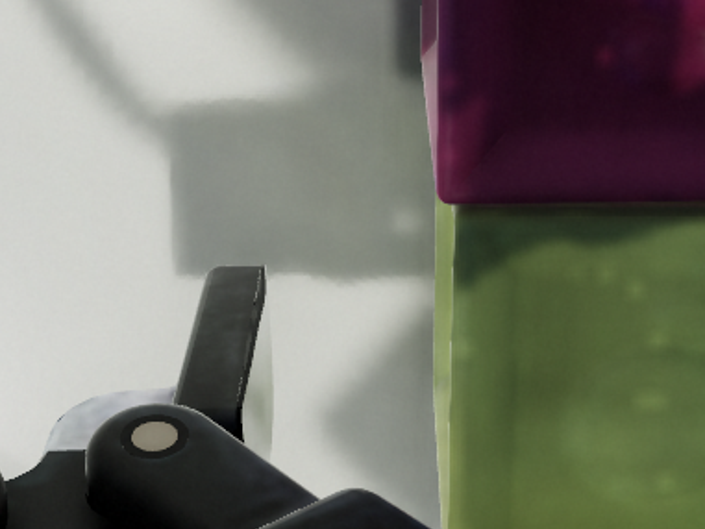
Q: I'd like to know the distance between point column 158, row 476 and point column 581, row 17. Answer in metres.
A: 0.064 m.
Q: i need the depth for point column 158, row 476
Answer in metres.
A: 0.111 m.
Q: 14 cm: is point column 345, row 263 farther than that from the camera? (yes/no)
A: Yes.
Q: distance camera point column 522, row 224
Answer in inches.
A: 5.6 in.
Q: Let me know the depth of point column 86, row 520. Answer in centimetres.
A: 11.4 cm.
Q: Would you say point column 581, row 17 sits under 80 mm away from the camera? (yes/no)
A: No.
